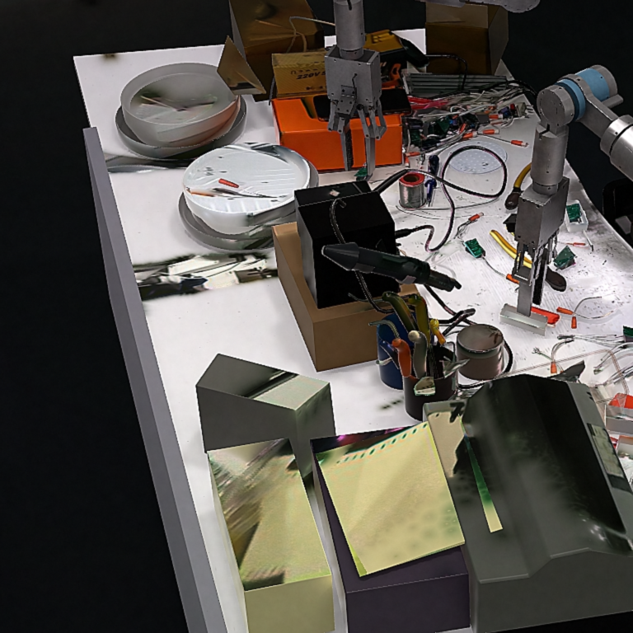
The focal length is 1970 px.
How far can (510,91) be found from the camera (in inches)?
138.98

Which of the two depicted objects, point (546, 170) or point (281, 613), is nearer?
point (281, 613)

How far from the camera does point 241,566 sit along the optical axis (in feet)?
8.117

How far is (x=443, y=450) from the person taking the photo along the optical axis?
2.614 meters

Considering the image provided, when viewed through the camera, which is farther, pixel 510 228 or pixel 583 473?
pixel 510 228

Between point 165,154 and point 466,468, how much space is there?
1073 millimetres

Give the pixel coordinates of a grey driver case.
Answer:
(511, 316)

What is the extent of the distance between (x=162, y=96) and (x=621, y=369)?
3.489ft

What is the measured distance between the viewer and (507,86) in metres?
3.512

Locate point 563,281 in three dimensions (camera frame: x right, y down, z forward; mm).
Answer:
(384, -54, 3064)

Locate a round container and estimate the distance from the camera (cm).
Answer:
(260,189), 319.9 cm

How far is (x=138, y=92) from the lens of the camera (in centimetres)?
353.4

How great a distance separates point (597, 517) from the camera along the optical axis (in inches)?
97.20

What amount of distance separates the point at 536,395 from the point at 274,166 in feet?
2.582

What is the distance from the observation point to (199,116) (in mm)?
3456

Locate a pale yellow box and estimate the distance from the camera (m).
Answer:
(255, 527), 2.529 m

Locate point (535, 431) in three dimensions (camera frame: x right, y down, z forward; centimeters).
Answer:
(28.8, 15.1, 259.3)

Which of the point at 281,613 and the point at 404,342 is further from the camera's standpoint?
the point at 404,342

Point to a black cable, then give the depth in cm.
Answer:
(420, 171), 320.0 cm

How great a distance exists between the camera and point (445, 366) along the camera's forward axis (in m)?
2.779

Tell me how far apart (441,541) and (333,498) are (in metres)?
0.164
